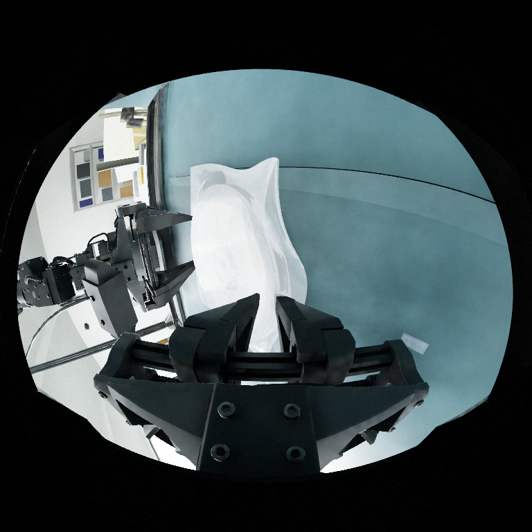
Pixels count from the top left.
how much further does the gripper need to advance to be level with pixel (186, 144)
Answer:
Roughly 6.6 in
how much further does the gripper need to advance to be level with pixel (276, 107)
Answer:
Roughly 0.9 in
how much further does the gripper need to advance to be level with pixel (167, 219)
Answer:
Roughly 3.8 in
how much to move the arm left or right and up or down so it lines up with pixel (167, 219)
Answer:
Left 5.0 in, up 1.9 in
Must the jaws be moved left so they line up with pixel (186, 144)? Answer yes or no.
Answer:
Yes
